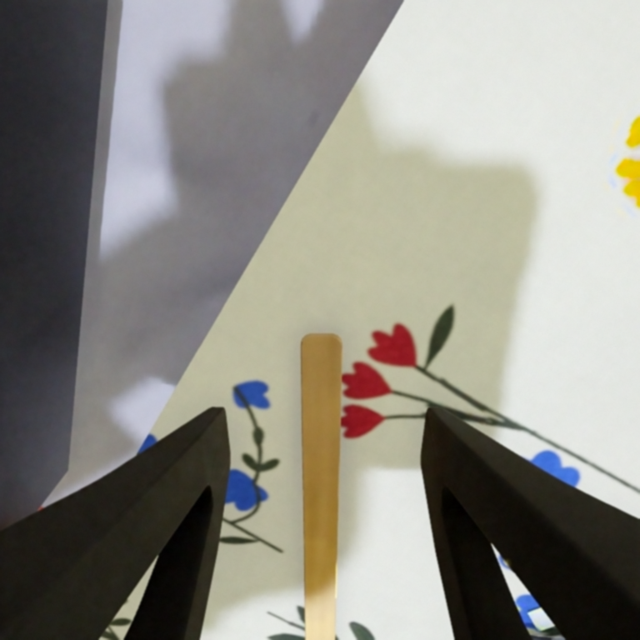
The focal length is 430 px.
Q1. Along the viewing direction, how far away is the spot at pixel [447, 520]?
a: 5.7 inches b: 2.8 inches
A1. b

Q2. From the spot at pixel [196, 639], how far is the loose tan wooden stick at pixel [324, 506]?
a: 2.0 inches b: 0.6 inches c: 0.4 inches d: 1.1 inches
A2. a

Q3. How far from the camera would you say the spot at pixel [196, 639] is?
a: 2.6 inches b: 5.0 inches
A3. a

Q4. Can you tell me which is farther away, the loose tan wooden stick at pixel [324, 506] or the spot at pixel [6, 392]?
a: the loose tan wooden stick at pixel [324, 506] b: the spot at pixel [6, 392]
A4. b

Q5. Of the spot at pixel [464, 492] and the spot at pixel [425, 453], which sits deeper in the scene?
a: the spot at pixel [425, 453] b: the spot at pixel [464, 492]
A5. a

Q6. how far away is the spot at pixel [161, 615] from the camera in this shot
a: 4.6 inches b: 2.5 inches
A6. b

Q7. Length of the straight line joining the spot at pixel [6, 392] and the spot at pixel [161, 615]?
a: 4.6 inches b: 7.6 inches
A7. b

